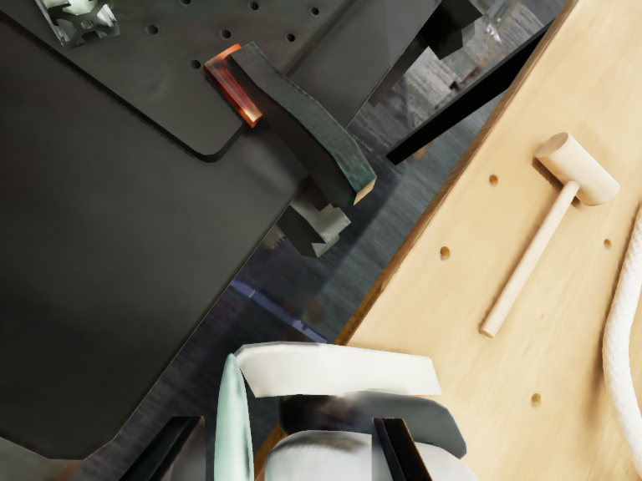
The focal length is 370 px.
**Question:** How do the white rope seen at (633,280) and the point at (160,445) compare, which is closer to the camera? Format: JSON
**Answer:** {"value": "point at (160,445)"}

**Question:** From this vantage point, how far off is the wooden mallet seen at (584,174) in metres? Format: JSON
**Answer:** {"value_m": 0.298}

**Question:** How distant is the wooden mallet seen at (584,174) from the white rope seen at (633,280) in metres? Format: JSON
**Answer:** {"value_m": 0.104}

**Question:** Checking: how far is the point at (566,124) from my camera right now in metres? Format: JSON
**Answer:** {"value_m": 0.342}

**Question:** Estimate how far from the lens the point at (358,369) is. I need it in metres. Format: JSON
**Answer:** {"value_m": 0.202}

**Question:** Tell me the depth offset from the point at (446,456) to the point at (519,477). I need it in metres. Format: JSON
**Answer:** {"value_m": 0.102}

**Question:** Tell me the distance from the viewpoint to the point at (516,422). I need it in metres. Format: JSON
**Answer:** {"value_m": 0.273}

